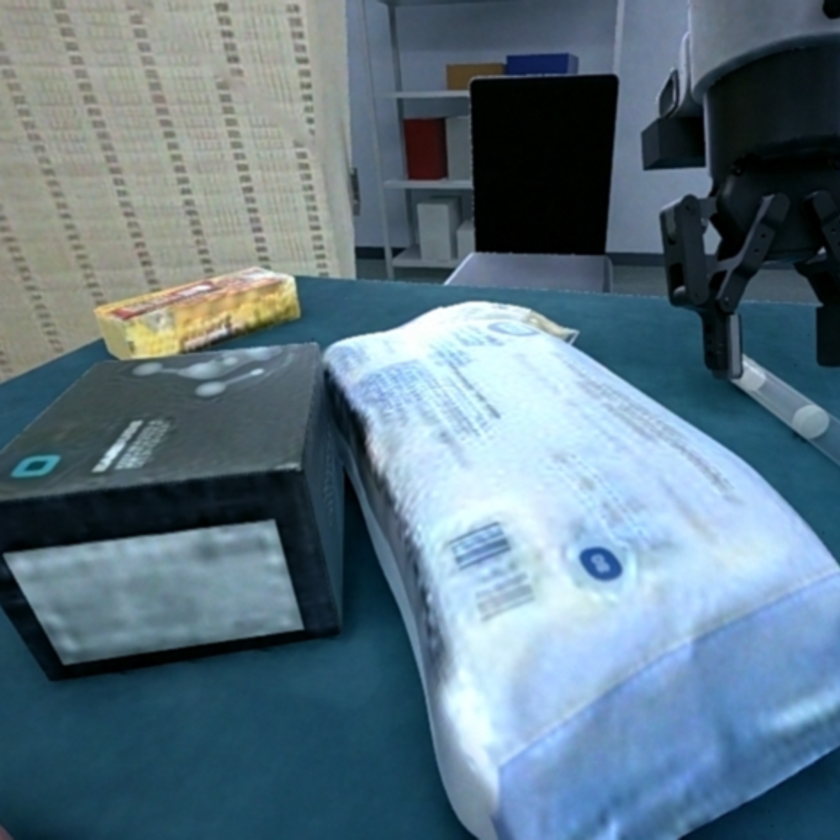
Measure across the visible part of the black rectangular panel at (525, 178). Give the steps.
Real size ≈ 39.2 cm
Opposite edges: (472, 175), (610, 183)
Size in the image = √((610 − 472)² + (183 − 175)²) = 138 px
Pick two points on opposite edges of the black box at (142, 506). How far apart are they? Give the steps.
Real size ≈ 12.8 cm
Opposite edges: (118, 360), (169, 663)
Size in the image = √((169 − 118)² + (663 − 360)²) = 307 px
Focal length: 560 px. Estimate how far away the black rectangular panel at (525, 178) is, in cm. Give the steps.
Depth = focal length × real size ÷ size in the image = 560 × 39.2 ÷ 138 = 159.1 cm
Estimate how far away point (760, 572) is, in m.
0.141
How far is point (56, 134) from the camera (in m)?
0.595
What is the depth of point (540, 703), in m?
0.119
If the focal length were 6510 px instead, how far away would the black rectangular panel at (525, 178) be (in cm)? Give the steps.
Depth = focal length × real size ÷ size in the image = 6510 × 39.2 ÷ 138 = 1849.2 cm
